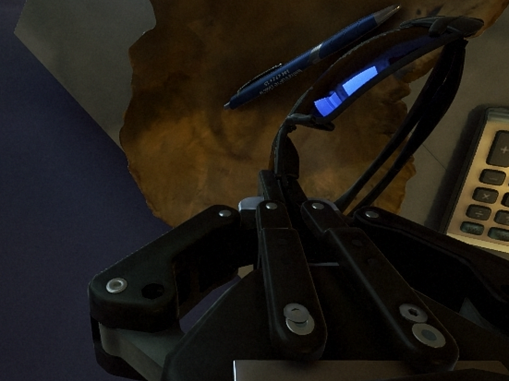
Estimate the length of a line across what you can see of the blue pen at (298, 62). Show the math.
True size ~ 13.9 cm
Opposite edges: (224, 105), (400, 4)
Size in pixels = sqrt((400 - 224)**2 + (105 - 4)**2) = 203 px
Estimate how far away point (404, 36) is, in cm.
12.7
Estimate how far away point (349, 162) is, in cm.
25.0
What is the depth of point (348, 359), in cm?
6.8
